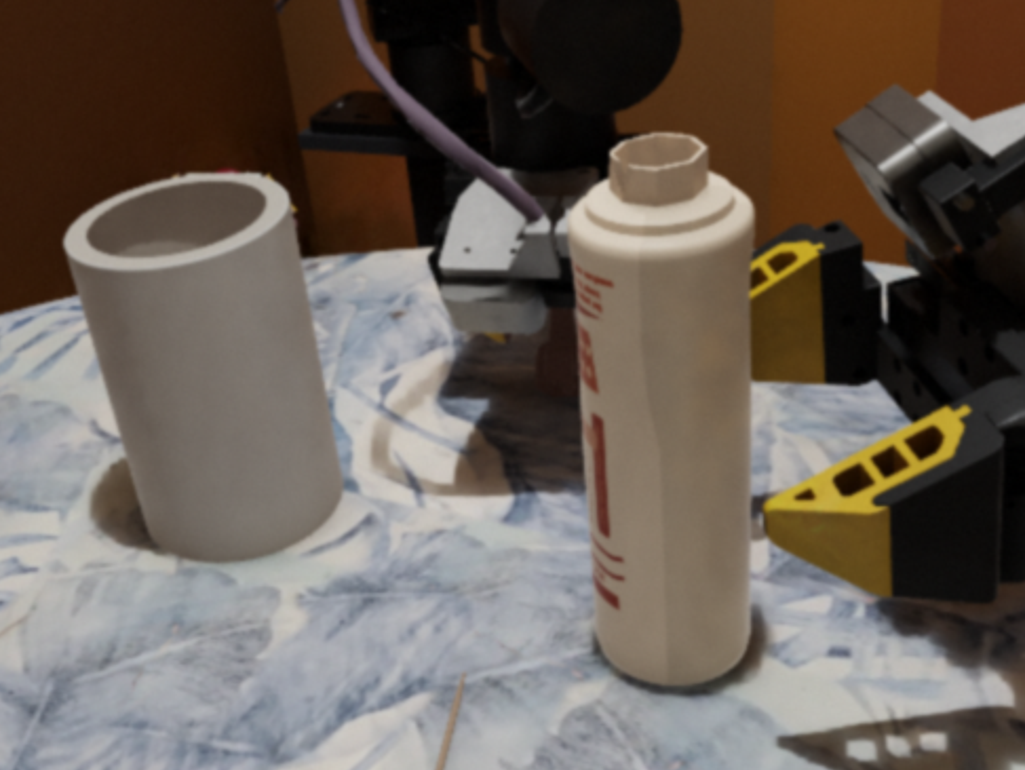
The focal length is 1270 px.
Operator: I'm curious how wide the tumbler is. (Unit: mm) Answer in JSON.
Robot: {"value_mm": 92}
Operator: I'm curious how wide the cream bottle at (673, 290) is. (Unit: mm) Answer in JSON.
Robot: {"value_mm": 55}
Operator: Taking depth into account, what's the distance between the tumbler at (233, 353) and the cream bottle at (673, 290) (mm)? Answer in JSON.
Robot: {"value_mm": 201}
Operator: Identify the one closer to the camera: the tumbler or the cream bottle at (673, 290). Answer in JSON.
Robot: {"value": "cream bottle"}
